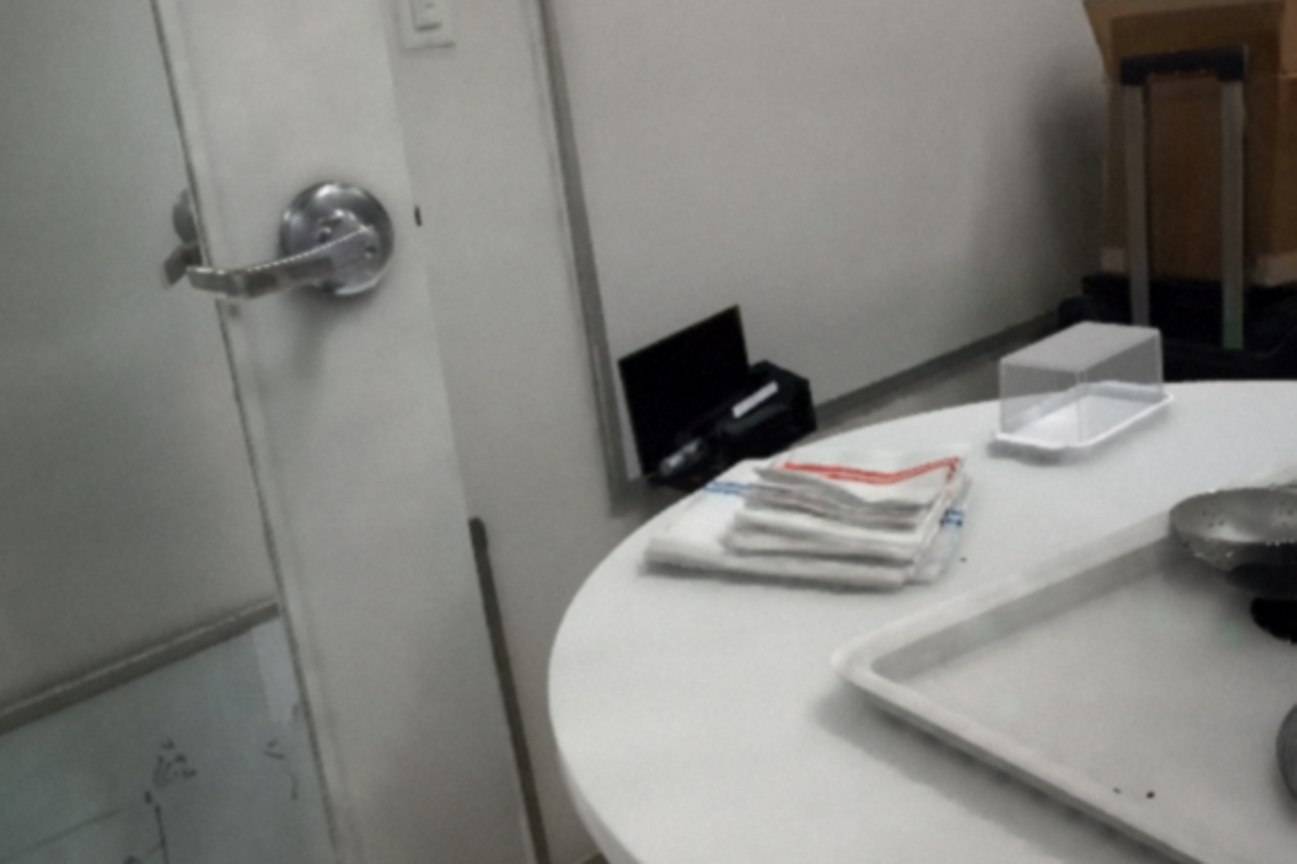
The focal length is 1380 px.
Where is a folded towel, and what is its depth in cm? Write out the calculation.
Location: (862, 484)
Endpoints: (745, 500), (952, 500)
Apparent size = 952 - 745 = 207 px
Real size: about 15.1 cm
Distance from the camera = focal length * real size / apparent size = 1380 * 15.1 / 207 = 100.7 cm
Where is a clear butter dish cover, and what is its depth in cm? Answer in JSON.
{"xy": [1124, 377], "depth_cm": 115.0}
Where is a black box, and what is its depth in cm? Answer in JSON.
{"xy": [739, 441], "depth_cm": 164.9}
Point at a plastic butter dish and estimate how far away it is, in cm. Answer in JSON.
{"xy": [1149, 416], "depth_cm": 118.0}
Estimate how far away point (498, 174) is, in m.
1.53
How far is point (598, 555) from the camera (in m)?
1.70
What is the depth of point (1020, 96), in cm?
204.8
